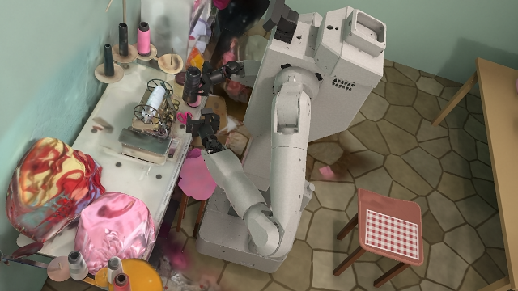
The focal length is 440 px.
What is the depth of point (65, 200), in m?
1.587
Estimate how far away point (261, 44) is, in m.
2.918
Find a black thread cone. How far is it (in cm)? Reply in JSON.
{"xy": [190, 76], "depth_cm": 179.2}
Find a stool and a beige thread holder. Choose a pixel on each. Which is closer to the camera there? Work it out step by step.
Stool: pixel (375, 229), depth: about 234.4 cm
Beige thread holder: pixel (165, 65), depth: about 211.5 cm
Depths: 211.5 < 234.4
Closer: beige thread holder
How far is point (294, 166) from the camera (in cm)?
135.9
